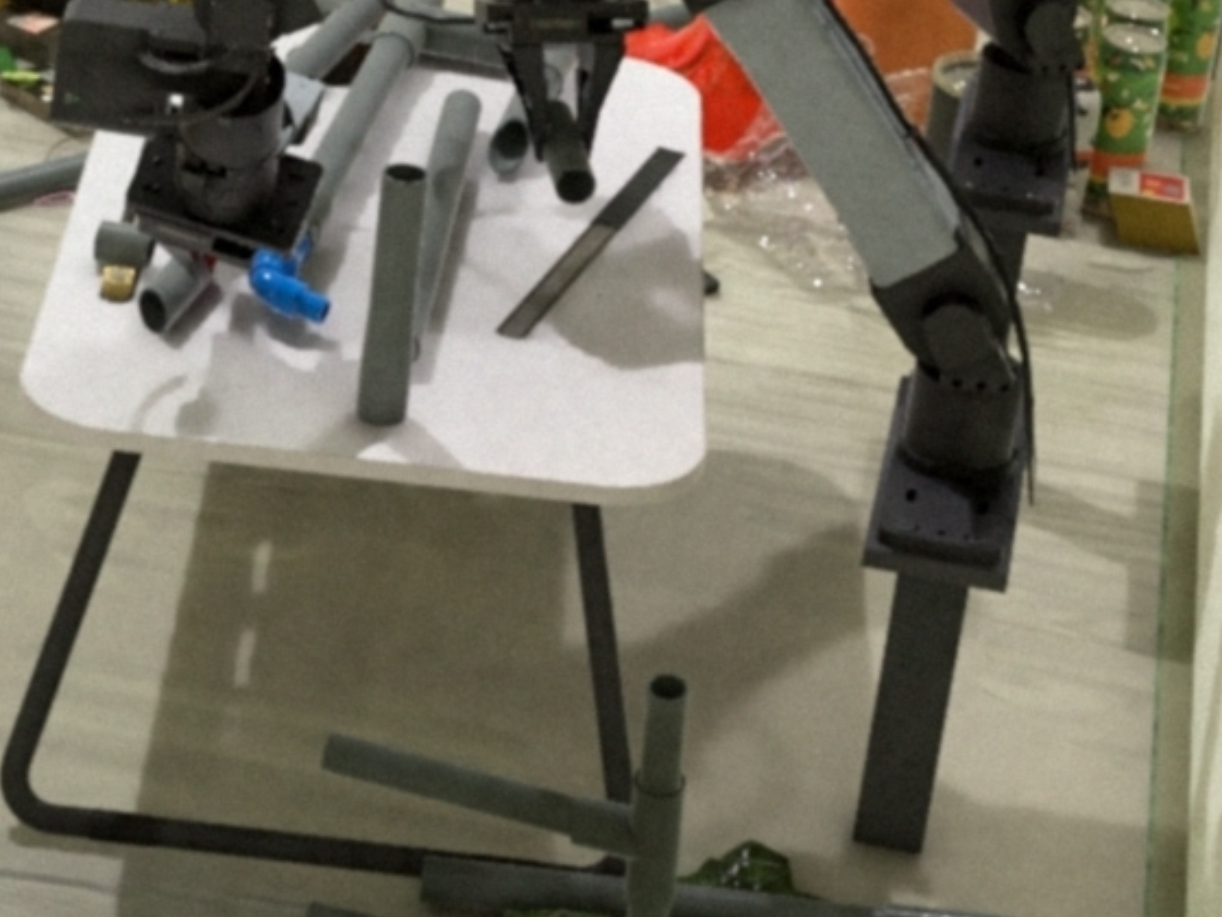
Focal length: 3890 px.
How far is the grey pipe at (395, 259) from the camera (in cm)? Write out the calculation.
True size ~ 15.5 cm
Opposite edges: (379, 426), (405, 163)
Size in pixels = sqrt((405 - 379)**2 + (426 - 163)**2) = 264 px
Depth = focal length * true size / size in pixels = 3890 * 15.5 / 264 = 228.4 cm
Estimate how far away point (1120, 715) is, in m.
2.467
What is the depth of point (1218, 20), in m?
3.235
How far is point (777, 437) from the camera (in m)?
2.756
